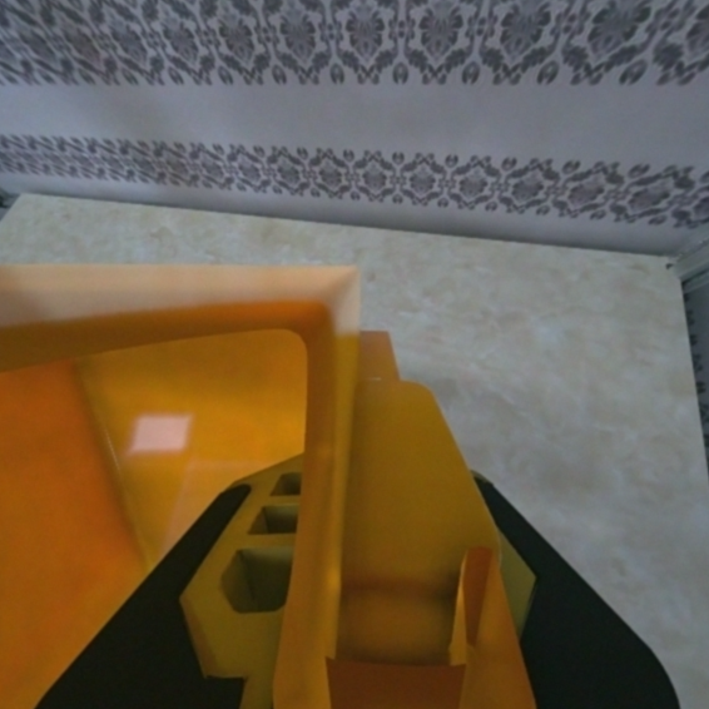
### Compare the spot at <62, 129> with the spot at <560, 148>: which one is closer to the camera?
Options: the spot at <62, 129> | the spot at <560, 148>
the spot at <560, 148>

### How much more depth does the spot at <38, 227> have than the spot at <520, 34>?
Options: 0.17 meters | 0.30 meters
0.30 meters

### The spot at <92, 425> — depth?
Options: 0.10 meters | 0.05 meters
0.10 meters

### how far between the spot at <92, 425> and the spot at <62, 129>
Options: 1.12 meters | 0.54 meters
0.54 meters

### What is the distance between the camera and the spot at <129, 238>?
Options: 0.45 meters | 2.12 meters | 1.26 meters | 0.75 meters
0.45 meters

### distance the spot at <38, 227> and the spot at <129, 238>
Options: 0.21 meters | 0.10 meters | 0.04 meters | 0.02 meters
0.21 meters

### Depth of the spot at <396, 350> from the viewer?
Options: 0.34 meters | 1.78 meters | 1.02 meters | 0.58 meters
0.34 meters

